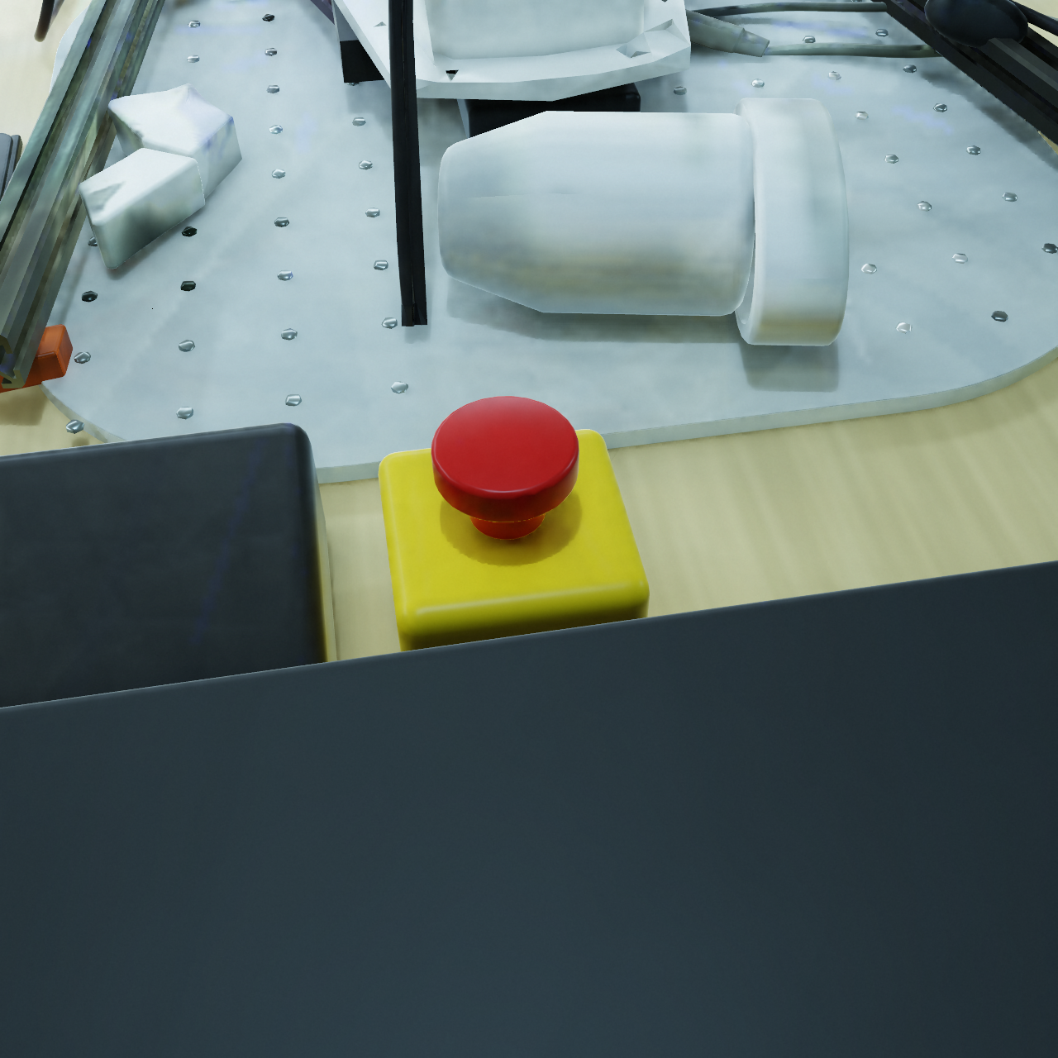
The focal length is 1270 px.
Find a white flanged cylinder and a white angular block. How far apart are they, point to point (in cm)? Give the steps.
White flanged cylinder: pixel (608, 213), depth ≈ 45.7 cm
White angular block: pixel (120, 214), depth ≈ 51.5 cm
Difference across the image ≈ 19.5 cm
Depth difference = 51.5 - 45.7 = 5.8 cm
Distance = √(difference across the image² + depth difference²) = √(19.5² + 5.8²) = 20.3 cm
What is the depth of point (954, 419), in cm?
47.6
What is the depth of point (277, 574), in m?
0.358
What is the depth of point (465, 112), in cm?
58.5
